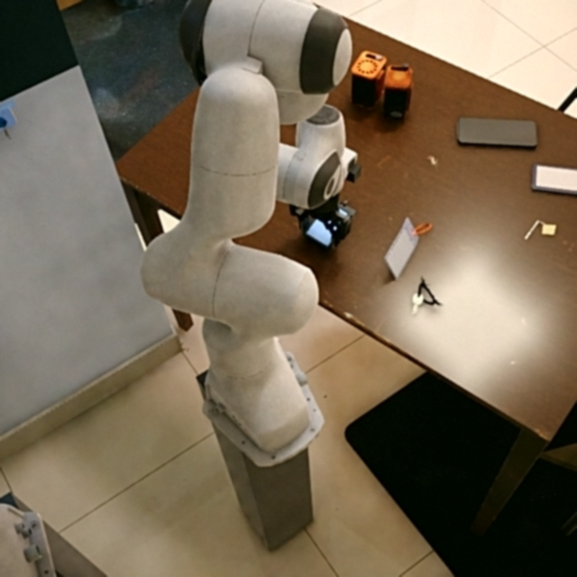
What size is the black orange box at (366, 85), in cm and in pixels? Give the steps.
Real span ≈ 12.7 cm
Edges: (365, 108), (369, 52)
Span in the image = √((369 - 365)² + (108 - 52)²) = 56 px
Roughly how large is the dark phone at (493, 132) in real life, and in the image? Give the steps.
Real span ≈ 17.4 cm
Edges: (458, 131), (536, 135)
Span in the image = √((536 - 458)² + (135 - 131)²) = 78 px
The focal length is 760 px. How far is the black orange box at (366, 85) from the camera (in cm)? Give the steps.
Distance = focal length × real span / span in the image = 760 × 12.7 / 56 = 172.4 cm
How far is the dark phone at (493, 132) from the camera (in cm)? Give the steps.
Distance = focal length × real span / span in the image = 760 × 17.4 / 78 = 169.5 cm
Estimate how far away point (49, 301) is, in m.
1.812
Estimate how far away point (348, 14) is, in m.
3.112
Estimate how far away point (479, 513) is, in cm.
186.8
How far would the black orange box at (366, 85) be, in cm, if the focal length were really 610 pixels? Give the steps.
Distance = focal length × real span / span in the image = 610 × 12.7 / 56 = 138.3 cm
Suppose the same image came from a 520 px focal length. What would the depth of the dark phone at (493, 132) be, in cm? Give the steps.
Distance = focal length × real span / span in the image = 520 × 17.4 / 78 = 116.0 cm
